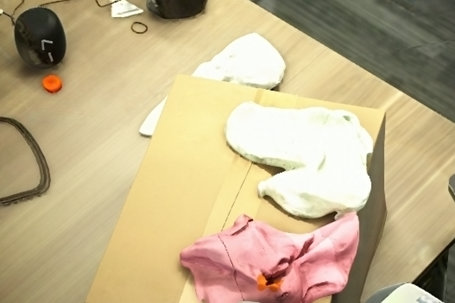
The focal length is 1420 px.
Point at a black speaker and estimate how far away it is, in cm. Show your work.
Position in the image: (47, 28)
Edge pixels: (32, 7), (47, 68)
Span in the image = √((47 - 32)² + (68 - 7)²) = 63 px
Physical span ≈ 11.9 cm
Distance = focal length × physical span / span in the image = 1420 × 11.9 / 63 = 268.2 cm
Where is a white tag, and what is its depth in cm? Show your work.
Position in the image: (124, 7)
Edge pixels: (110, 10), (137, 6)
Span in the image = √((137 - 110)² + (10 - 6)²) = 27 px
Physical span ≈ 5.3 cm
Distance = focal length × physical span / span in the image = 1420 × 5.3 / 27 = 278.7 cm
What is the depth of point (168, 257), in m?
2.115
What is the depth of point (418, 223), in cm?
248.2
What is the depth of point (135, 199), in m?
2.187
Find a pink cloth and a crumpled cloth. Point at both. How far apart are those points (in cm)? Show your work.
Pink cloth: at (242, 275), depth ≈ 203.0 cm
Crumpled cloth: at (288, 140), depth ≈ 219.6 cm
Difference across the image ≈ 20.0 cm
Depth difference = 219.6 - 203.0 = 16.6 cm
Distance = √(difference across the image² + depth difference²) = √(20.0² + 16.6²) = 26.0 cm
